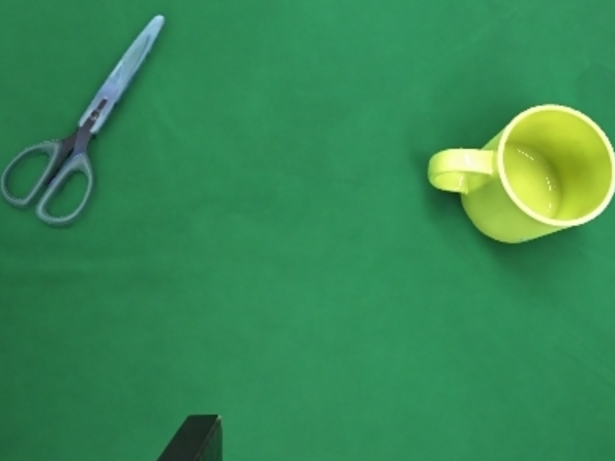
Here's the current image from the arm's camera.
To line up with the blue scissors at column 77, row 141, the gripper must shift left.
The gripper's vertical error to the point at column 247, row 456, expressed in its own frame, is 135 millimeters down.
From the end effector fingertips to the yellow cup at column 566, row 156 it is 394 millimeters.
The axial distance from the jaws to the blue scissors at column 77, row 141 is 341 millimeters.
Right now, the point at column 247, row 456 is 355 millimeters from the gripper tips.
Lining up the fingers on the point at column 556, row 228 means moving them 118 millimeters to the right and 27 millimeters up.
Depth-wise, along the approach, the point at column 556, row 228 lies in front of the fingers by 295 millimeters.
